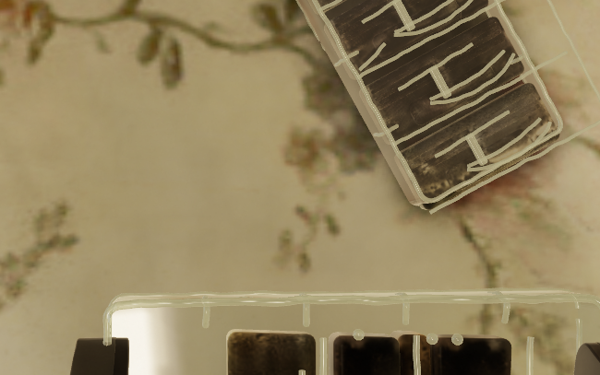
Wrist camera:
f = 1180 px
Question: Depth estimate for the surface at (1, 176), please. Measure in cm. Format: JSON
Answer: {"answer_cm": 28.7}

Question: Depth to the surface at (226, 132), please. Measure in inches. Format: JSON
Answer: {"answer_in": 11.3}

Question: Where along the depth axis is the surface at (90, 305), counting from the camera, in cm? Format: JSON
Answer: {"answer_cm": 28.5}

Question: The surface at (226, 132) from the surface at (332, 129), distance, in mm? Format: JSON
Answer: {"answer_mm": 26}

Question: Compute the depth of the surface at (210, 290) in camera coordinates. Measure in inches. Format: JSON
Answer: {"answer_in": 11.2}

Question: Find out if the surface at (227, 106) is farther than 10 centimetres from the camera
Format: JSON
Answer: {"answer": true}

